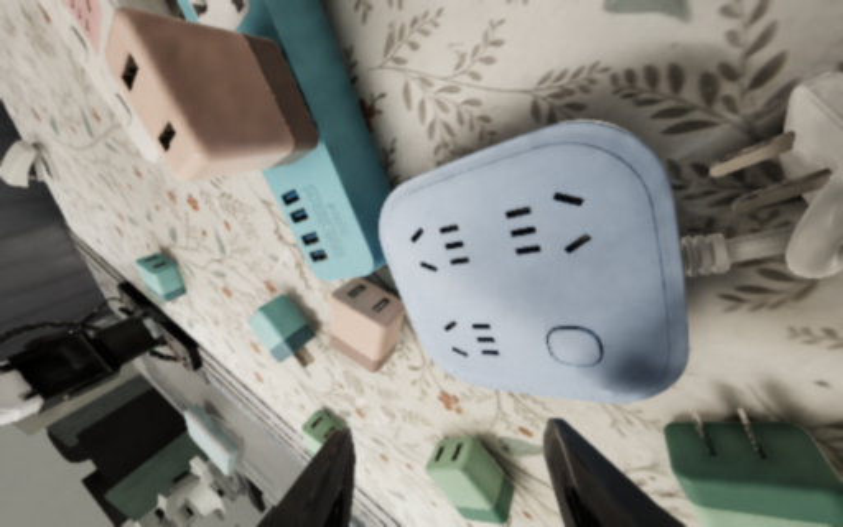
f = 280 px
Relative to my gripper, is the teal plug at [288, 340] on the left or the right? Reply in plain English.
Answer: Confirmed: left.
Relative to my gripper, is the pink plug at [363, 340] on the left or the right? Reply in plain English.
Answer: Confirmed: left.
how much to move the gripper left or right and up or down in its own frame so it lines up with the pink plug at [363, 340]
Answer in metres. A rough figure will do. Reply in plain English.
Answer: Go 0.04 metres left and 0.02 metres down.
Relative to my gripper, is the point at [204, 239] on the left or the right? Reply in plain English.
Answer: Confirmed: left.
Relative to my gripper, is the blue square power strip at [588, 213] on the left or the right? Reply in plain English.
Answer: Confirmed: right.
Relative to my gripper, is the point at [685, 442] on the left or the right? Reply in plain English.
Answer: Confirmed: right.
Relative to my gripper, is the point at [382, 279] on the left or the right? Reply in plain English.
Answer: Confirmed: left.
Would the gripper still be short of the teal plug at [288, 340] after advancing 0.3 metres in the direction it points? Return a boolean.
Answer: false
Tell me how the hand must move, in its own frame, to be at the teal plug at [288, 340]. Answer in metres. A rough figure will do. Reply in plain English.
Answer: It's 0.11 metres left, 0.05 metres down and 0.12 metres forward in the gripper's frame.
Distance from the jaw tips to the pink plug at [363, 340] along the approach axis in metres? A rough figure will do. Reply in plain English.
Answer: Looks like 0.07 metres.
